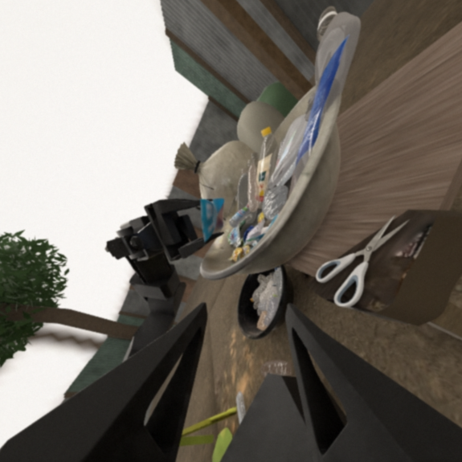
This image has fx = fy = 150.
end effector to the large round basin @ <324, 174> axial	0.170m
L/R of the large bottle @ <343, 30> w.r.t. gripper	right
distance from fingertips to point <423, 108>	0.384m
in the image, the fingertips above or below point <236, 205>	below
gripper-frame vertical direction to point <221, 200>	up
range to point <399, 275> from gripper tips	0.167m
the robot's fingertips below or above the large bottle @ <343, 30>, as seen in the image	below
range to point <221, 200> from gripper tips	0.216m
